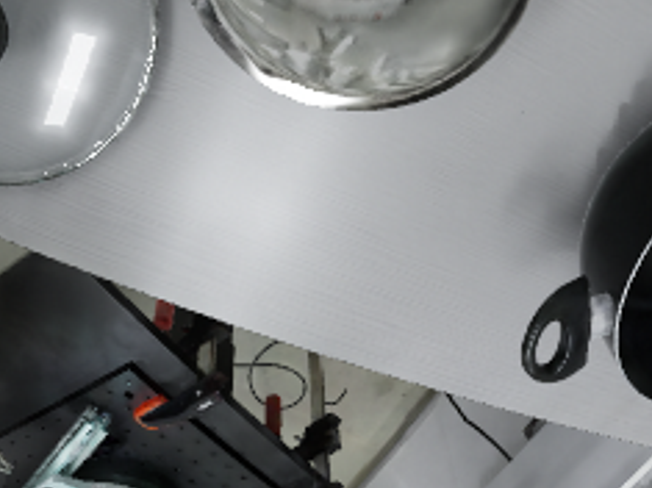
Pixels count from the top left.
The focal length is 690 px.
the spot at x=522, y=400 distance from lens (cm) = 63.0
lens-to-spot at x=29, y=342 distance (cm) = 60.2
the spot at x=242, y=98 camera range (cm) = 44.9
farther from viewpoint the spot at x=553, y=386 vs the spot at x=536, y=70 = spot at x=553, y=386
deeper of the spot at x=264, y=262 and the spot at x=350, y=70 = spot at x=264, y=262
